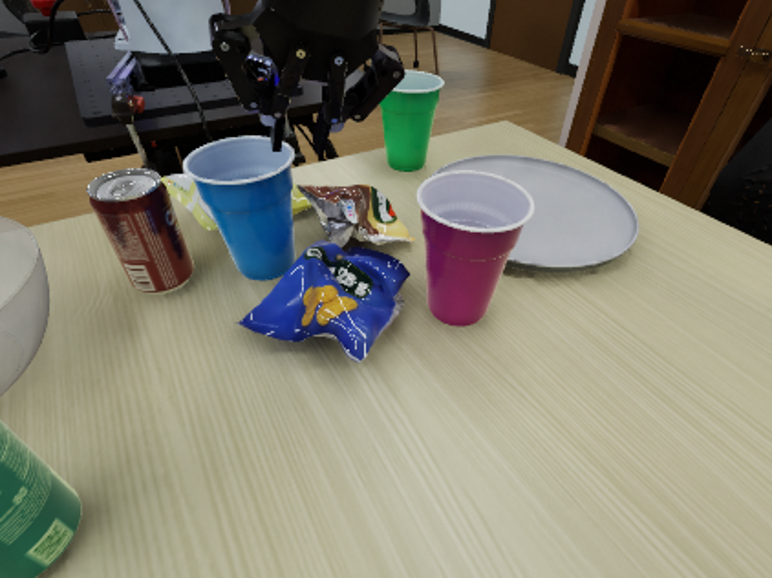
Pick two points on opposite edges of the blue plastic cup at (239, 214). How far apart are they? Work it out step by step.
Actual size ≈ 12.8 cm
Opposite edges: (238, 137), (240, 272)
Size in pixels = √((240 − 238)² + (272 − 137)²) = 135 px
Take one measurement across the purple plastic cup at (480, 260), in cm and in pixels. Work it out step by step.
Actual size ≈ 12.8 cm
Opposite edges: (472, 170), (485, 314)
Size in pixels = √((485 − 472)² + (314 − 170)²) = 145 px
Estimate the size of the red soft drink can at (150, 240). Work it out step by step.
Actual size ≈ 11.4 cm
Opposite edges: (115, 170), (175, 289)
Size in pixels = √((175 − 115)² + (289 − 170)²) = 133 px
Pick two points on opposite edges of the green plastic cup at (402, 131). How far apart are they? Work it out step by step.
Actual size ≈ 13.9 cm
Opposite edges: (394, 169), (417, 71)
Size in pixels = √((417 − 394)² + (169 − 71)²) = 101 px
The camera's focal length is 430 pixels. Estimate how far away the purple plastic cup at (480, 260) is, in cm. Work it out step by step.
Distance = focal length × actual size ÷ size in pixels = 430 × 12.8 ÷ 145 = 38.0 cm
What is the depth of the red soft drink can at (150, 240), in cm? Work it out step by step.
Distance = focal length × actual size ÷ size in pixels = 430 × 11.4 ÷ 133 = 36.9 cm
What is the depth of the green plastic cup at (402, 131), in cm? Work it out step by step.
Distance = focal length × actual size ÷ size in pixels = 430 × 13.9 ÷ 101 = 59.2 cm
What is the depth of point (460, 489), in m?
0.279
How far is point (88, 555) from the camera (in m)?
0.241
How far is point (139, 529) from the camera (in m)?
0.252
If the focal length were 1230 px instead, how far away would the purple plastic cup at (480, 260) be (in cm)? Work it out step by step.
Distance = focal length × actual size ÷ size in pixels = 1230 × 12.8 ÷ 145 = 108.6 cm
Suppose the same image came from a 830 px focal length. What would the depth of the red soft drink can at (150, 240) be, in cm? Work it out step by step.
Distance = focal length × actual size ÷ size in pixels = 830 × 11.4 ÷ 133 = 71.1 cm
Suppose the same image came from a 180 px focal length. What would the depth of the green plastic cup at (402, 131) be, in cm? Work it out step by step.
Distance = focal length × actual size ÷ size in pixels = 180 × 13.9 ÷ 101 = 24.8 cm
